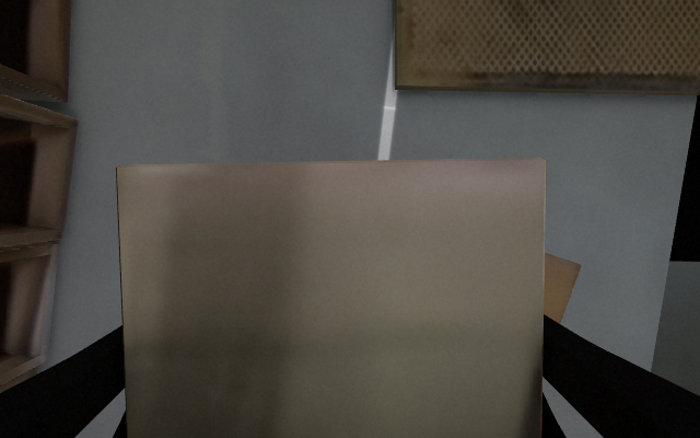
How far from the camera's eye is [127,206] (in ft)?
0.244

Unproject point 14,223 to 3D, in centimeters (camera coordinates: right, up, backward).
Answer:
(-23.3, -0.3, -26.3)

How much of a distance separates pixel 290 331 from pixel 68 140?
0.273 m

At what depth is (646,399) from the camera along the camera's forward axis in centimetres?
5.7

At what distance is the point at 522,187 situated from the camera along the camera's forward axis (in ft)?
0.250

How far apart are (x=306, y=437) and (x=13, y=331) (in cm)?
29.7

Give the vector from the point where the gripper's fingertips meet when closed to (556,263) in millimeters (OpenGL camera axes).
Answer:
(112, 2, -89)

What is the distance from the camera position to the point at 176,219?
0.246ft

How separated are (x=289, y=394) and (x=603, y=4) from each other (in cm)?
33.5

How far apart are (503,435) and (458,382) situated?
1.5cm

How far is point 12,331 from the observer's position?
266 mm

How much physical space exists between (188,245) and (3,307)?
28.9 centimetres

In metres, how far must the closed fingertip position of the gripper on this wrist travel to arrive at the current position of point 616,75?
0.288

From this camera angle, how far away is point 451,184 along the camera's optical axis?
0.248 ft

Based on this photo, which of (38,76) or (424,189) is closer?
(424,189)

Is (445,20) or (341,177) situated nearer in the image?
(341,177)

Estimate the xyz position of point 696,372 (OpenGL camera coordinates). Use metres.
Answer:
(0.509, -0.226, -0.555)

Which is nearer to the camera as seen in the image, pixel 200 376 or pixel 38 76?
pixel 200 376

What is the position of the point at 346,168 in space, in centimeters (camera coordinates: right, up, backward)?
(-0.1, 1.0, -7.5)

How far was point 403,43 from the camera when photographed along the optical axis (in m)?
0.267

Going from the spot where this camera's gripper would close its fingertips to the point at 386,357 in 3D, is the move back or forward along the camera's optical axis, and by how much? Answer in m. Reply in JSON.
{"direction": "back", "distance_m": 0.032}

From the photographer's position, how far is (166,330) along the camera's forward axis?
7.6cm

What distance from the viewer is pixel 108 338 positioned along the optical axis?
0.259 feet

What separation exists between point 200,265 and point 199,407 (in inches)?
1.16

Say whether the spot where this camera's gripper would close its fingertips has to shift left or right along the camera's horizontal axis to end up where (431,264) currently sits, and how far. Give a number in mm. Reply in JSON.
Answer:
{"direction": "right", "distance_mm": 20}
